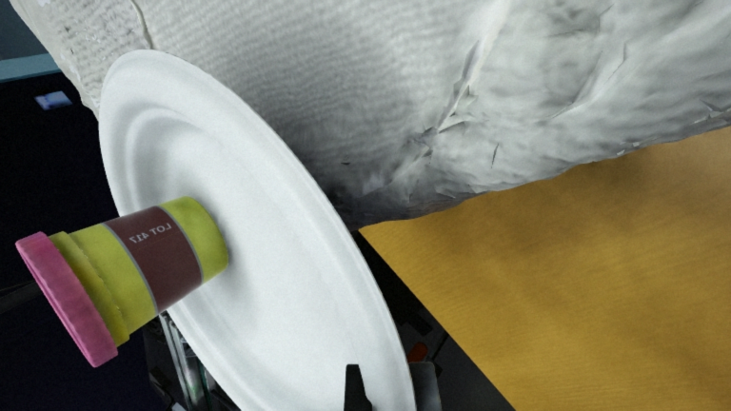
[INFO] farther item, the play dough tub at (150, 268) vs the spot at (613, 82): play dough tub at (150, 268)
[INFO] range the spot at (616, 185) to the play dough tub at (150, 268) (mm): 259
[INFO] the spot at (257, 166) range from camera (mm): 82
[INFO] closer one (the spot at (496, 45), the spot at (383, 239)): spot at (496, 45)
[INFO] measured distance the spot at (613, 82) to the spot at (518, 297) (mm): 278
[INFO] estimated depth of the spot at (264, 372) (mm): 182
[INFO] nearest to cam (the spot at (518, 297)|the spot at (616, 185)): spot at (616, 185)
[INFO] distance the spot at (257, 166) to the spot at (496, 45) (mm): 62
